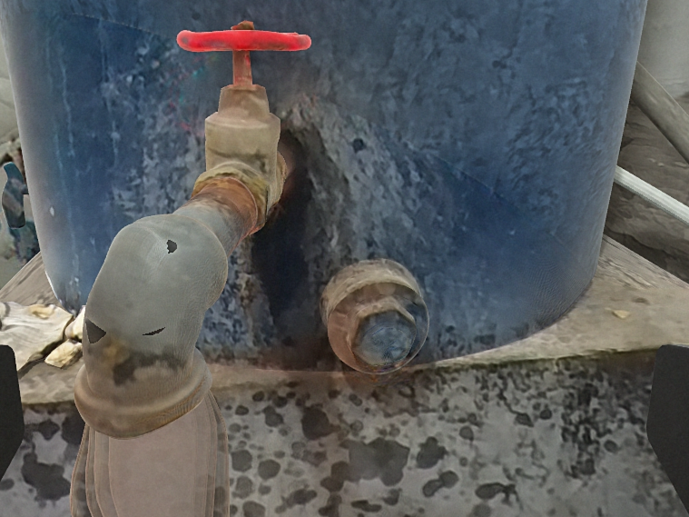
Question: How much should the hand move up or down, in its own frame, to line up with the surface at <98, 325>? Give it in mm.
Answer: down: 17 mm

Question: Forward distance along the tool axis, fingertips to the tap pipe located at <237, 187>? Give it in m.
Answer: approximately 0.141 m

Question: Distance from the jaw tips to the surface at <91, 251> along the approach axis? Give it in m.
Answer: approximately 0.285 m

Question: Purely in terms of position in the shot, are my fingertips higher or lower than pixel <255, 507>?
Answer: higher

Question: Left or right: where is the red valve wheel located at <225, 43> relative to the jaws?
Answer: left

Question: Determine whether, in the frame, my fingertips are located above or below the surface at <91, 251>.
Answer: below

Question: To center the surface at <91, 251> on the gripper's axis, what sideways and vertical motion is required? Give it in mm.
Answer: left: 175 mm, down: 71 mm

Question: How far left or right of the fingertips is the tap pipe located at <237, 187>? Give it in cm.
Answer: left: 4.0 cm

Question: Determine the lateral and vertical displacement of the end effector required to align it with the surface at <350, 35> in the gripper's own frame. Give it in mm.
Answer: right: 8 mm, up: 70 mm

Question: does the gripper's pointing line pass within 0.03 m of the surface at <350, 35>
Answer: no

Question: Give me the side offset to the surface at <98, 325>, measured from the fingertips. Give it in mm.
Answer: left: 59 mm

